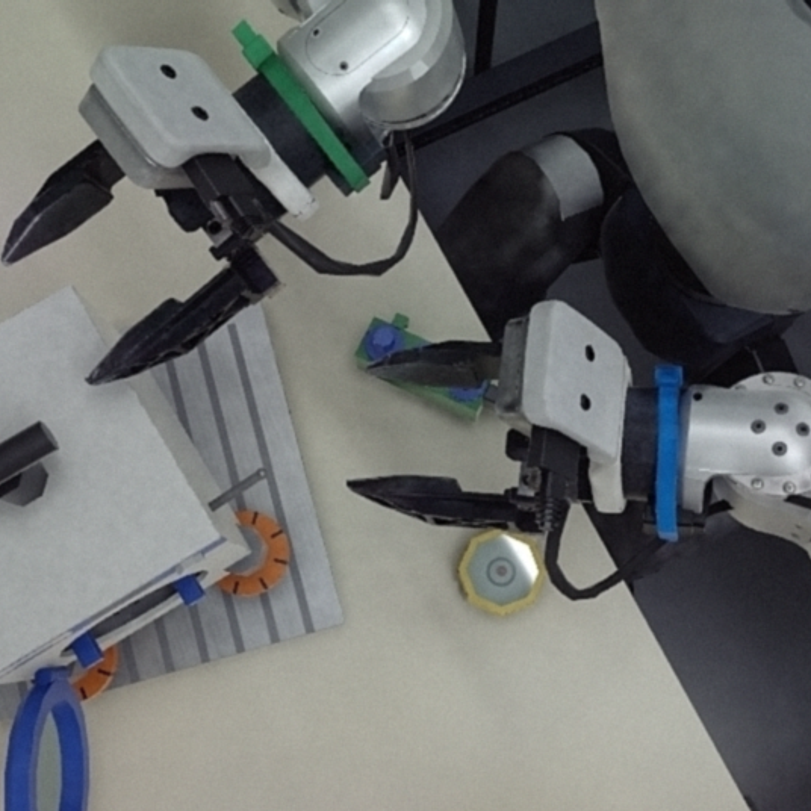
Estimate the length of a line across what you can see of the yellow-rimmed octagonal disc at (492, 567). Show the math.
Real size ≈ 4.7 cm
Opposite edges: (463, 555), (540, 588)
Size in pixels = √((540 − 463)² + (588 − 555)²) = 84 px
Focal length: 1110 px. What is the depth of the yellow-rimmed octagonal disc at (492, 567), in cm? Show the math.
Distance from the camera = focal length × real size / size in pixels = 1110 × 4.7 / 84 = 62.1 cm
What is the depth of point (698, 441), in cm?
45.0
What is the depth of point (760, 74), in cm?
40.7
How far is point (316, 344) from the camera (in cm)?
67.0
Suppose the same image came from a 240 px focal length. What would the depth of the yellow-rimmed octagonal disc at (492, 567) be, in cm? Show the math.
Distance from the camera = focal length × real size / size in pixels = 240 × 4.7 / 84 = 13.4 cm
